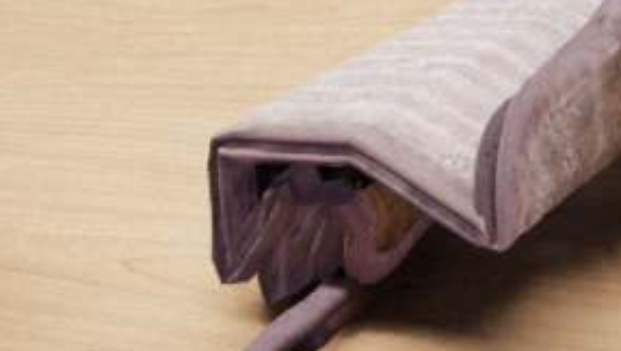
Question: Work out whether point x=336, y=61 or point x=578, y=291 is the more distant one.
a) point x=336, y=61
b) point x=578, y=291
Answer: a)

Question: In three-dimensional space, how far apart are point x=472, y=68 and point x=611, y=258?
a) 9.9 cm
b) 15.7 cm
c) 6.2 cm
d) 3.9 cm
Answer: c)

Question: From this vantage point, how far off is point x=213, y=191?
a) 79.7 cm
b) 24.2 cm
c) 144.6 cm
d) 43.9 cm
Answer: b)

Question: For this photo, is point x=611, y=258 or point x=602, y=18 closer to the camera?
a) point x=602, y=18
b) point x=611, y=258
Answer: a)

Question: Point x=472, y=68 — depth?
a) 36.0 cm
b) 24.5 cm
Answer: b)

